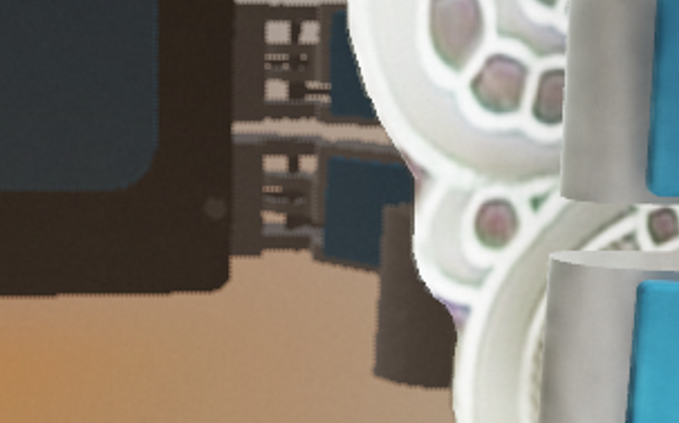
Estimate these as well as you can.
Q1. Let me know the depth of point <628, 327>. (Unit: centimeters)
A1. 13 centimetres

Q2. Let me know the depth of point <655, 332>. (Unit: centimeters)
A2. 13 centimetres

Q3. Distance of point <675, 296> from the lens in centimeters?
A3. 13 centimetres

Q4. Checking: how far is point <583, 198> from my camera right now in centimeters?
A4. 13 centimetres

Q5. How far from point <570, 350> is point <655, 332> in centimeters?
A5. 1 centimetre

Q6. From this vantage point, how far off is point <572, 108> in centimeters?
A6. 13 centimetres

